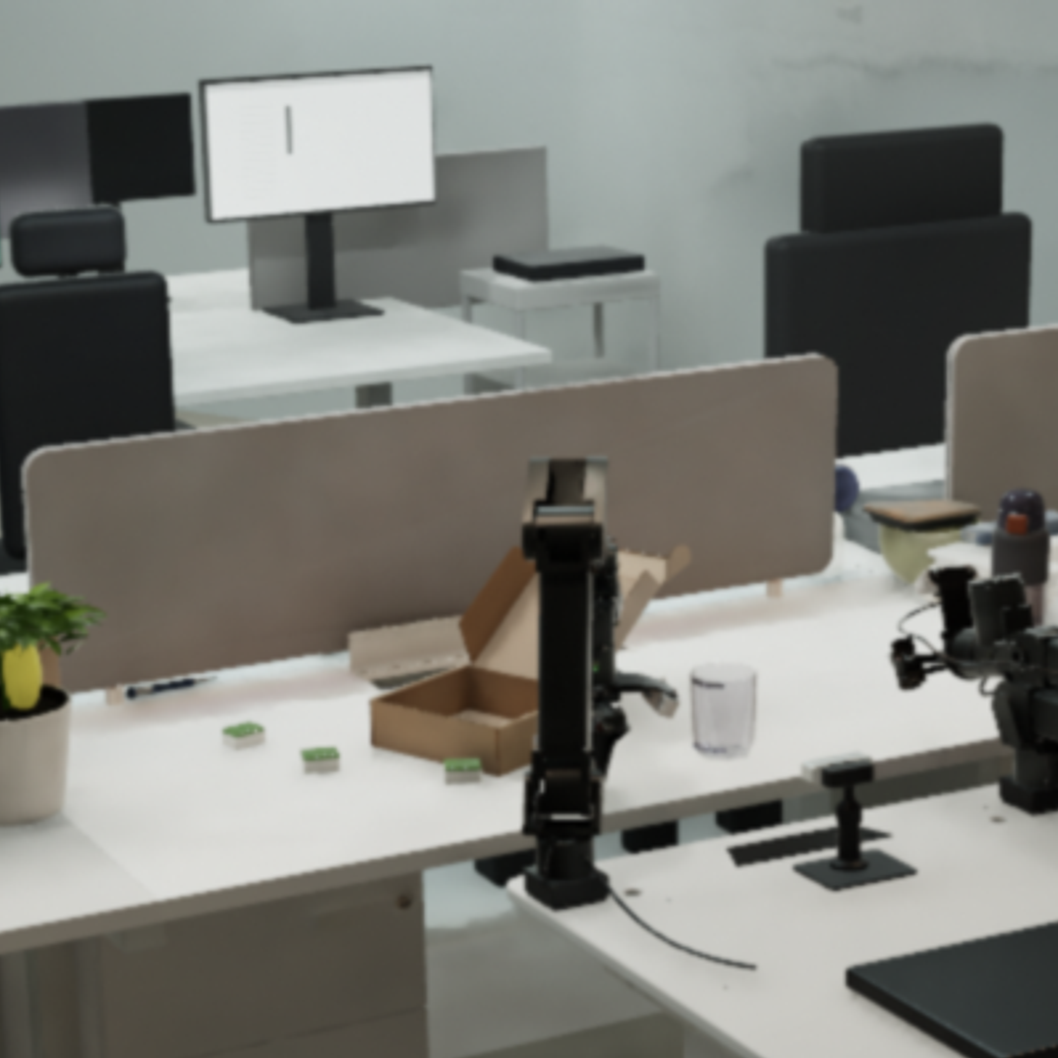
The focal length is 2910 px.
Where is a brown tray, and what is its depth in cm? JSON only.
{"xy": [894, 518], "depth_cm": 418.1}
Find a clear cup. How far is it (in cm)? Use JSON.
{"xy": [735, 685], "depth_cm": 344.4}
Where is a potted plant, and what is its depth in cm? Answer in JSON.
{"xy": [1, 754], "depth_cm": 325.8}
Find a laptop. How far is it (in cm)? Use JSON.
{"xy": [1027, 987], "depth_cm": 272.2}
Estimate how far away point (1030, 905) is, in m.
2.998
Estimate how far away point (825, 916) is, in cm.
298.3
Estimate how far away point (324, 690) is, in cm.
378.9
